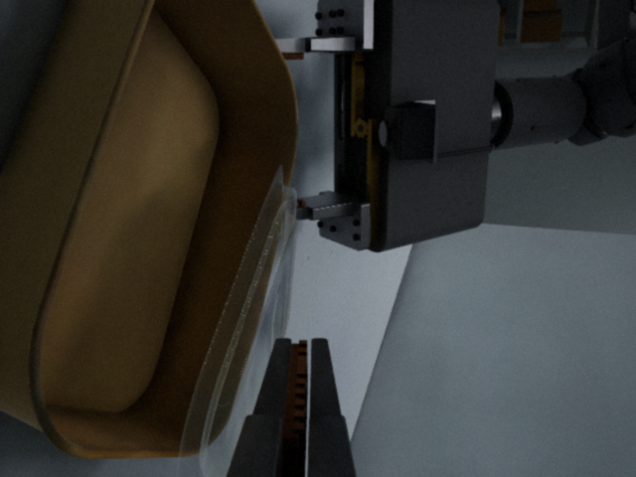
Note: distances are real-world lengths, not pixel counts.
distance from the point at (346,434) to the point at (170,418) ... 14.0 centimetres
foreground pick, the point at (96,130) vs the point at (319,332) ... the point at (96,130)
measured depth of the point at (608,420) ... 59.3 centimetres
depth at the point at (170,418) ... 21.5 centimetres
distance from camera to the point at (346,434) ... 9.4 centimetres
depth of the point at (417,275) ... 84.1 centimetres
